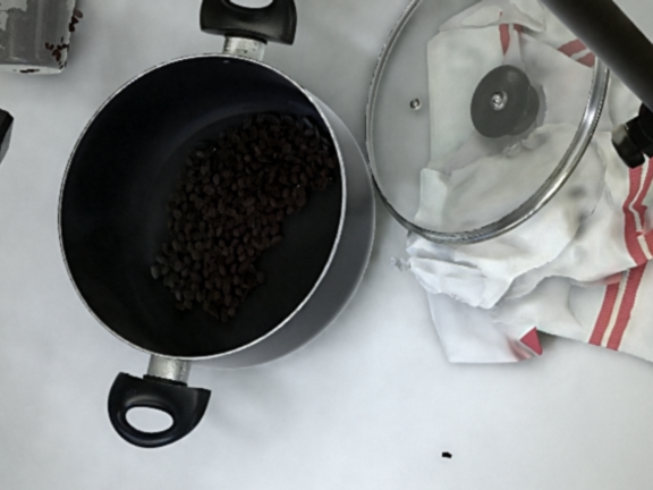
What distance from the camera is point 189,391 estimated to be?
191.5cm

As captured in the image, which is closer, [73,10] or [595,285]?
[595,285]

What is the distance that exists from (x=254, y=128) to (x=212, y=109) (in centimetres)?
4.5

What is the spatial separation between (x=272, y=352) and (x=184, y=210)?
176 millimetres

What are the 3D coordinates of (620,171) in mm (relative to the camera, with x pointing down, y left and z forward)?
(-56, -224, 1893)

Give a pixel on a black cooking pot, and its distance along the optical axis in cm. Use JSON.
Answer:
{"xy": [322, 279], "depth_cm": 189.3}

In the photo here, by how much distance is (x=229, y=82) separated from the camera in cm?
203.0

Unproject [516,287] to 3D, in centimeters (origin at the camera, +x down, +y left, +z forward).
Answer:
(3.3, -14.6, 191.7)

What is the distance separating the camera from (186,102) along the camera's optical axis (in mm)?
2049

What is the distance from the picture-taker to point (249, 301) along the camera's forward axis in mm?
2021

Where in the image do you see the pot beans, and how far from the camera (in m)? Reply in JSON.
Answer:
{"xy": [246, 260], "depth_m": 2.025}

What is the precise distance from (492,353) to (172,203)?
1.010 feet

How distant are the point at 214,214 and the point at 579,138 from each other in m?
0.345

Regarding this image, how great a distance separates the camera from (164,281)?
2045 mm

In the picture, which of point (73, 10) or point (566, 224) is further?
point (73, 10)

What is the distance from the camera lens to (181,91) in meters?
2.032

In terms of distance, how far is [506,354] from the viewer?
1.932 meters

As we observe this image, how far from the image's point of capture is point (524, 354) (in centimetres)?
192.0
